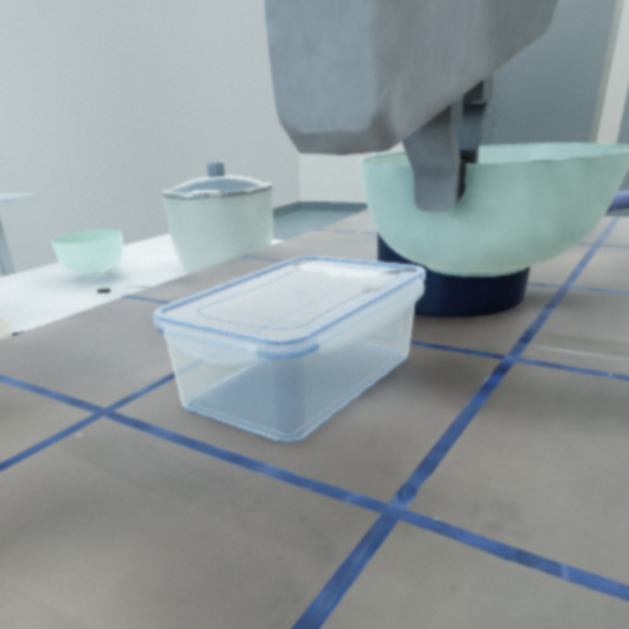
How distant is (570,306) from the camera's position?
602 millimetres

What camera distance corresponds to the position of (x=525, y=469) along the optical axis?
317 mm

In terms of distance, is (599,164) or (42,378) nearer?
(599,164)

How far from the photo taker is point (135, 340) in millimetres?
551

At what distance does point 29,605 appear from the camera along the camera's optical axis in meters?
0.22

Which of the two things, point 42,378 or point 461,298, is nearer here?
point 42,378

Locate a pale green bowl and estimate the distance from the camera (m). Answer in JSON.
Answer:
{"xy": [101, 247], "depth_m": 1.149}

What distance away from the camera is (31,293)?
3.489 feet

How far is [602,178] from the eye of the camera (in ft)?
0.87

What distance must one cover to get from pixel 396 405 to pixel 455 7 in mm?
263

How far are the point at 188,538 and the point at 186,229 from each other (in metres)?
0.91

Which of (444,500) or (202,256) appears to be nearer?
(444,500)

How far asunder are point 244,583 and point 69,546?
0.10m

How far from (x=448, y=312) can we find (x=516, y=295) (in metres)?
0.07

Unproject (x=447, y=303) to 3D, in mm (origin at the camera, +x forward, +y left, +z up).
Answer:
(571, -132, 5)

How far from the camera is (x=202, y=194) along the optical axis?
1072 millimetres

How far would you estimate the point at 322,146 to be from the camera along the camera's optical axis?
0.573 feet

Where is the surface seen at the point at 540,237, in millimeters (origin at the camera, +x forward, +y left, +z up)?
(271, -103, 32)
